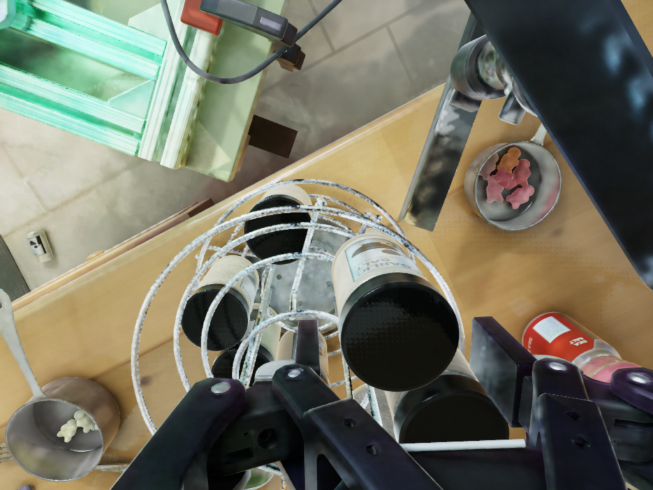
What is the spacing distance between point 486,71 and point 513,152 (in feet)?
0.55

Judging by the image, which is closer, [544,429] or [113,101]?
[544,429]

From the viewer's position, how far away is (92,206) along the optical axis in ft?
4.14

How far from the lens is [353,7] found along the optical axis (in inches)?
45.81

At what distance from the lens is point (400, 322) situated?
165mm

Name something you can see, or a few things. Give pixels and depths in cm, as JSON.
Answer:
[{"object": "metal container", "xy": [25, 429], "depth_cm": 41.2}, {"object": "pink jelly sweet", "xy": [496, 194], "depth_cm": 38.1}, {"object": "metal spice rack", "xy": [303, 286], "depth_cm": 39.5}]

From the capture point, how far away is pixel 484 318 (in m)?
0.16

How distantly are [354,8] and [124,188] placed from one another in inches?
31.15

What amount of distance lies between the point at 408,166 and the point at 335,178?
63 mm

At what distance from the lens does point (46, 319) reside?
0.41m

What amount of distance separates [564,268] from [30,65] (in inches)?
21.91

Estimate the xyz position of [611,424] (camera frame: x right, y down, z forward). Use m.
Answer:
(0.073, 0.046, 0.115)

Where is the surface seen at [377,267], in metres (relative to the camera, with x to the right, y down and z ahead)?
(0.021, 0.009, 0.185)

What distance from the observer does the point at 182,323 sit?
0.982 feet

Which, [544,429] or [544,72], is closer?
[544,429]

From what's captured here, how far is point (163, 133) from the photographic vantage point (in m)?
0.44

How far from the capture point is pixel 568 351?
14.16 inches

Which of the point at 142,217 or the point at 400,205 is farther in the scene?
the point at 142,217
